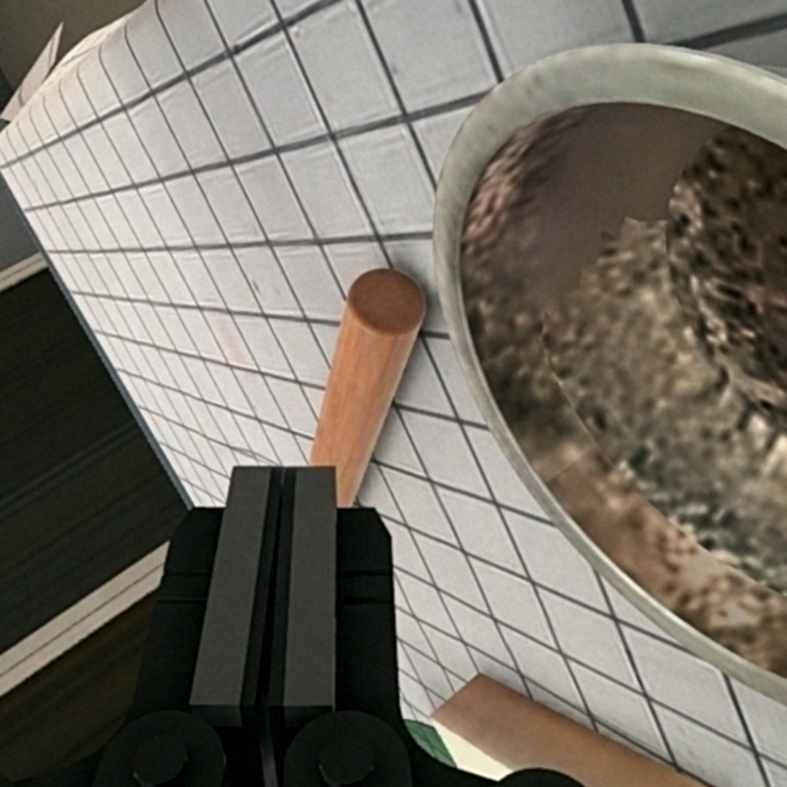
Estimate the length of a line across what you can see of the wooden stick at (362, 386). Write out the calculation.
Actual size ≈ 2.6 cm
Edges: (329, 374), (391, 397)
Size in pixels = √((391 - 329)² + (397 - 374)²) = 66 px
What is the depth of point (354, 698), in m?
0.10
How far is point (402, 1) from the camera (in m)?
0.26
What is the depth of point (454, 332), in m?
0.22
